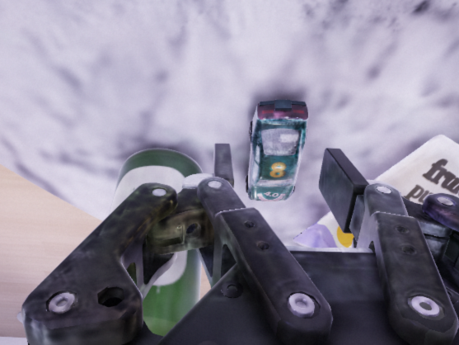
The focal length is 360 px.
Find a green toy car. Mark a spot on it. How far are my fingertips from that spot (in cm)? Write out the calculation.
Where the fingertips would meet: pixel (274, 162), depth: about 17.3 cm
Green toy car: pixel (273, 128), depth: about 16.7 cm
Ahead = object depth - fingertip depth = 16.7 - 17.3 = -0.6 cm
Right of the fingertips: about -0.2 cm
Down from the fingertips: about -1.6 cm
Total distance = sqrt(ahead^2 + right^2 + down^2) = sqrt((-0.6)^2 + (-0.2)^2 + (-1.6)^2) = 1.7 cm
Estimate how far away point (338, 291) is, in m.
0.084
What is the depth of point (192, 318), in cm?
7.6
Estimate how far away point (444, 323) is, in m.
0.070
